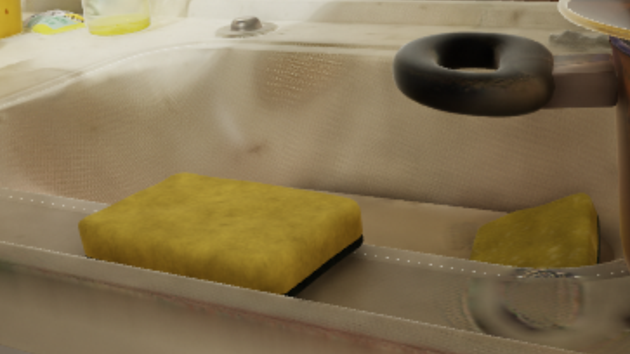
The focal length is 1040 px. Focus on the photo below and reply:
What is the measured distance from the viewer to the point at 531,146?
0.714 metres

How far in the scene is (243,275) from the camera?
39.2cm

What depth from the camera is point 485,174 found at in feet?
2.395

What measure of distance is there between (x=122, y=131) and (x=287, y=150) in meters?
0.128

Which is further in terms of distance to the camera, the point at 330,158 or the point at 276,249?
the point at 330,158

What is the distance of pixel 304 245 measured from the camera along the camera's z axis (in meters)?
0.402

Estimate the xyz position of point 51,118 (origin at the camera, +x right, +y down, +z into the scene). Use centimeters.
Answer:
(-19.0, -4.2, 74.6)

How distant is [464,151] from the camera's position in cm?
73.9

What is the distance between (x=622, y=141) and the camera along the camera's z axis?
1.167 ft

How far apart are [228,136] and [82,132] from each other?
0.122 metres

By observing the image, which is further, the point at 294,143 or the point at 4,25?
the point at 4,25

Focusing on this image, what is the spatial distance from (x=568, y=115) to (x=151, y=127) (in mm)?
323

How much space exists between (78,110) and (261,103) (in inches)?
5.65

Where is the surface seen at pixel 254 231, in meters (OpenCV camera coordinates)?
(-0.024, 0.022, 0.412)

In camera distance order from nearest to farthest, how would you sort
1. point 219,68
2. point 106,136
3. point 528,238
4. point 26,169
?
point 528,238 < point 26,169 < point 106,136 < point 219,68

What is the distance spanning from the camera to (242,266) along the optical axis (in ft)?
1.285

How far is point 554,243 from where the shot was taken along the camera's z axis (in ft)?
1.976

